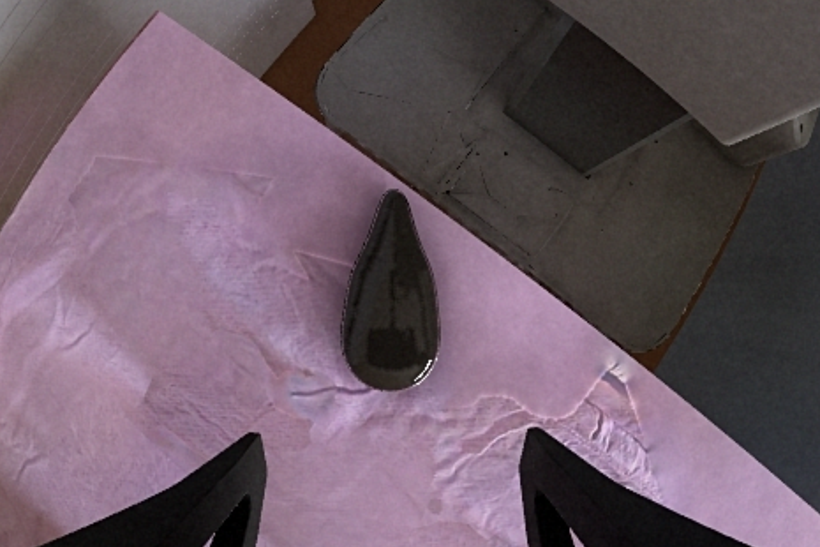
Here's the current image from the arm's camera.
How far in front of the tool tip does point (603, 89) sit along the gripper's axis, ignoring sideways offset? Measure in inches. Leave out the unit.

11.2

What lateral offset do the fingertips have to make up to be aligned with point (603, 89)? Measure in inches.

right: 6.3

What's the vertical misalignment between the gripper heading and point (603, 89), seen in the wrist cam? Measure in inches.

up: 3.0

